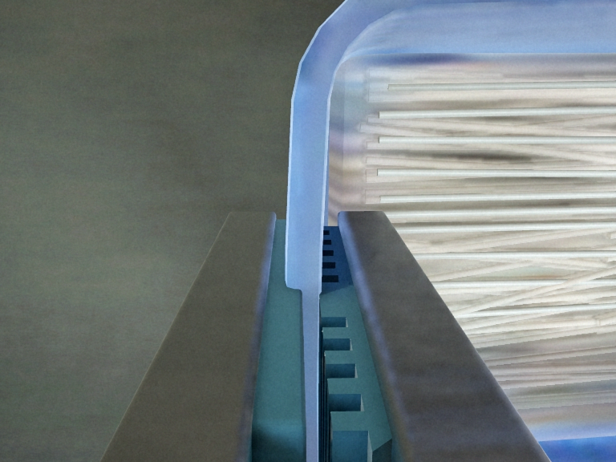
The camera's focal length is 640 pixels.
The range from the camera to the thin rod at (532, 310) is 93 mm.
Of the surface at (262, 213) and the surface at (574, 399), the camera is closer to the surface at (262, 213).
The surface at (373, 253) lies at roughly 63 mm from the camera.
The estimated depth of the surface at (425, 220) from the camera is 88 mm.
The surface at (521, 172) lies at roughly 87 mm from the camera.
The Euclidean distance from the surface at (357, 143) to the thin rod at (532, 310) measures 36 mm.
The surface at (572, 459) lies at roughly 97 mm from the camera.
